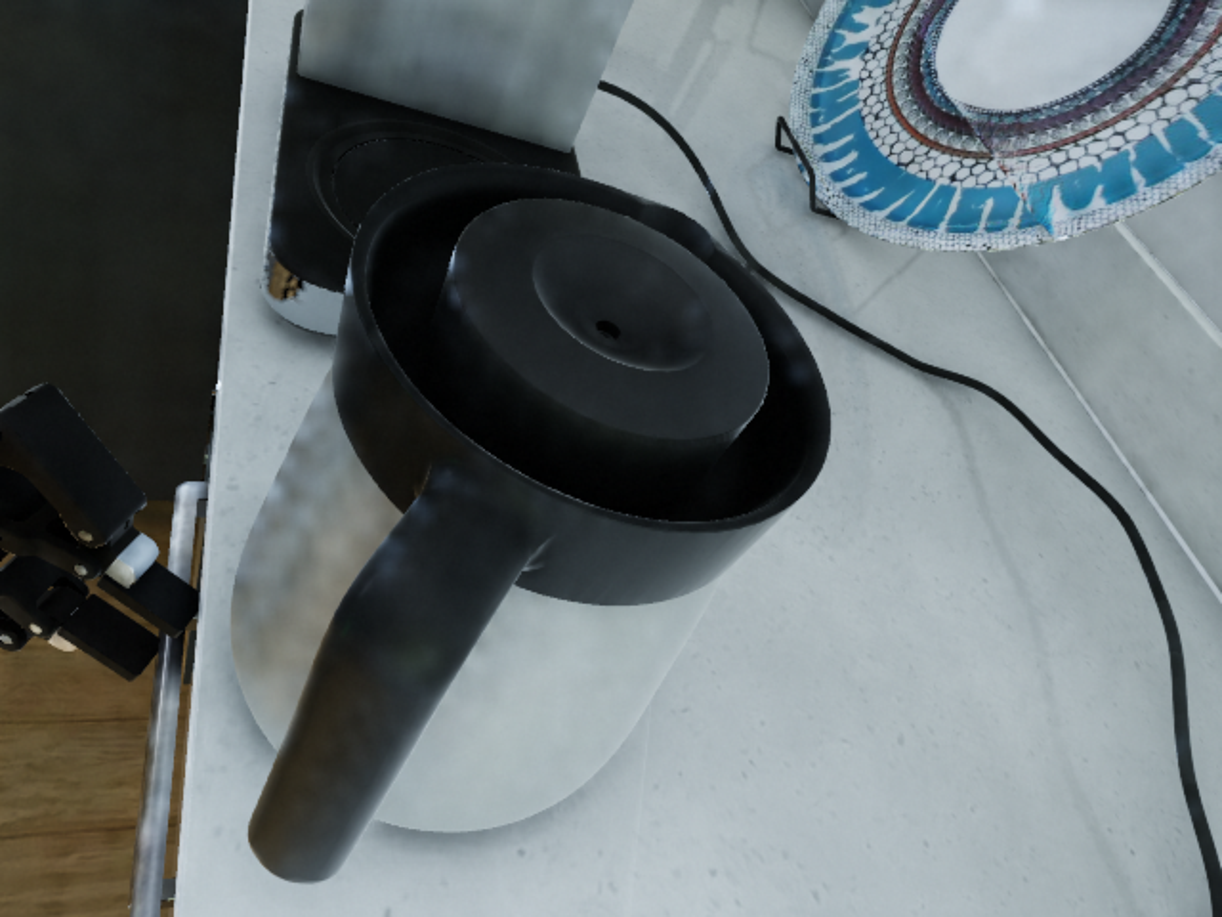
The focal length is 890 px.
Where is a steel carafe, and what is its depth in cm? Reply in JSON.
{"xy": [449, 587], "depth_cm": 17.0}
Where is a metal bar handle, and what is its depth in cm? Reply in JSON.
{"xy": [163, 721], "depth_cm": 35.8}
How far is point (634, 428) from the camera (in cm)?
20.0
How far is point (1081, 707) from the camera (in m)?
0.479
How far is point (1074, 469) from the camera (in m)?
0.563
